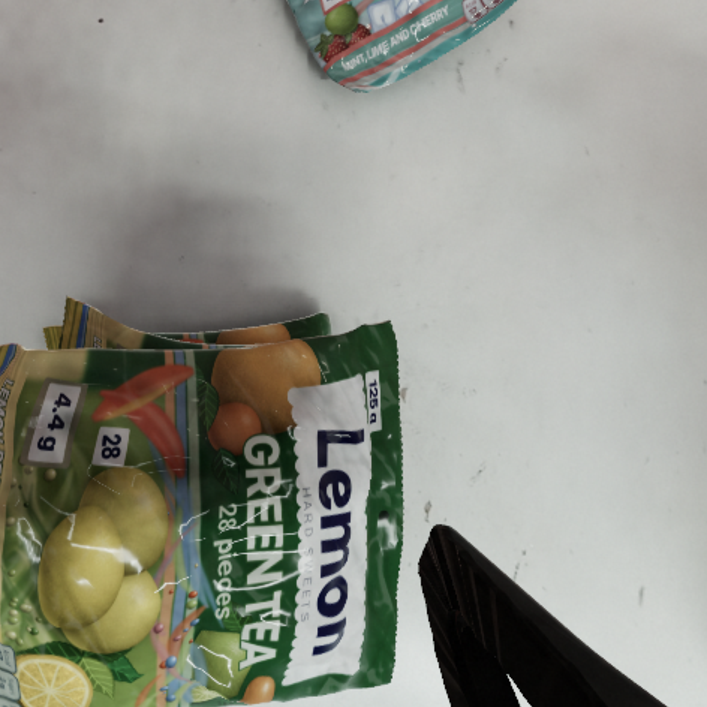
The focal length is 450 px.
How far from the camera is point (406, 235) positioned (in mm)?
281

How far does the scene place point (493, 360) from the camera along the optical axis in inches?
11.57

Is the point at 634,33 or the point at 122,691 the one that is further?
the point at 634,33

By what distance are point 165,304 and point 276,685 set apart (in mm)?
176

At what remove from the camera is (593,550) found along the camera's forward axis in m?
0.31

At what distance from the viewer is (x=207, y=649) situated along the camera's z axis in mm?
140

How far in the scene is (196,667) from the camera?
0.14 m

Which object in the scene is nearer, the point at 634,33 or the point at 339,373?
the point at 339,373

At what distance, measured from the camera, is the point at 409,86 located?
28.7cm

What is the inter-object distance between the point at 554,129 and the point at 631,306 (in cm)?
11.5

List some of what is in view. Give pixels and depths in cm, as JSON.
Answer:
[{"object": "yellow-green snack bag", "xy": [240, 477], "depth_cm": 13.6}]

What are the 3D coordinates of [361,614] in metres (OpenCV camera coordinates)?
(-0.003, 0.087, 0.169)

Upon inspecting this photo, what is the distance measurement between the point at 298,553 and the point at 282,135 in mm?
226

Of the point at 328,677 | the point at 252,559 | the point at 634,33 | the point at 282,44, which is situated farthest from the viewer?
the point at 634,33

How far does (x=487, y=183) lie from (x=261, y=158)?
13.7 cm

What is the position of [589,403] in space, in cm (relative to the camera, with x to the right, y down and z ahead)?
(12.0, 2.5, 31.0)

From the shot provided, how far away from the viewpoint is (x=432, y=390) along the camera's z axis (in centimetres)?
28.2

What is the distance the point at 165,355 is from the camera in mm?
134
